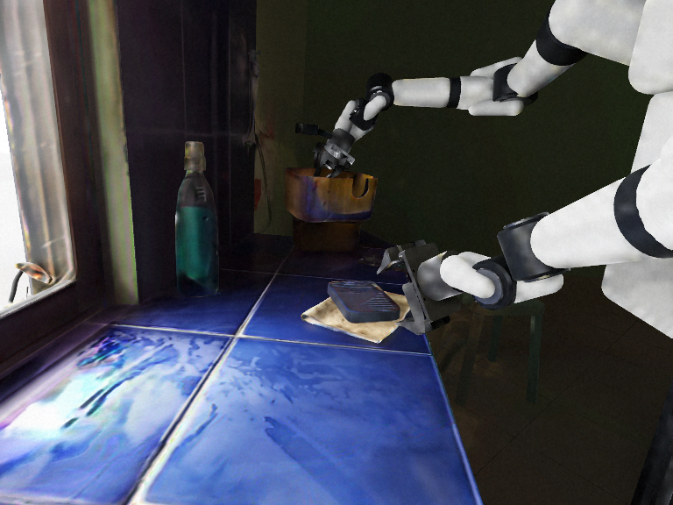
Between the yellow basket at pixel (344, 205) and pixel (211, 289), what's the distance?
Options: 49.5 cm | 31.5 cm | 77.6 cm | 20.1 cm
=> 31.5 cm
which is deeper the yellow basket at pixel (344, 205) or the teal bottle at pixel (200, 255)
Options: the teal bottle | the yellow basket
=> the yellow basket
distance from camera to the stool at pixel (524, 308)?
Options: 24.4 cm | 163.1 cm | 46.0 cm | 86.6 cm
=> 163.1 cm
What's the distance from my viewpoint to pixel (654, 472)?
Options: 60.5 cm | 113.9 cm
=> 60.5 cm
